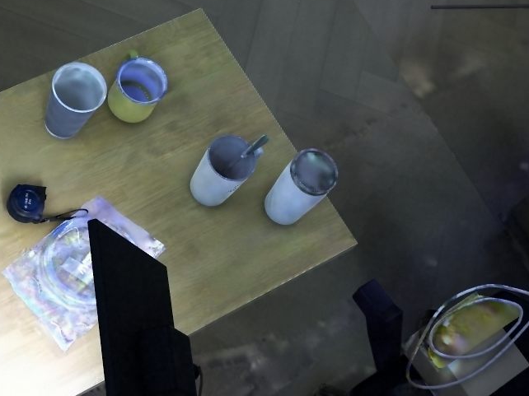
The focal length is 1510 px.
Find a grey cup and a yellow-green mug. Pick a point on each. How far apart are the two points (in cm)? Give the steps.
Grey cup: pixel (68, 113), depth ≈ 244.1 cm
Yellow-green mug: pixel (152, 81), depth ≈ 259.9 cm
Gap across the image ≈ 14.3 cm
Depth gap = 259.9 - 244.1 = 15.8 cm
Distance = sqrt(gap across the image^2 + depth gap^2) = sqrt(14.3^2 + 15.8^2) = 21.3 cm
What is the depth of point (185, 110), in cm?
264.4
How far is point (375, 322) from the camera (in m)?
2.787
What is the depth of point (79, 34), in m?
3.443
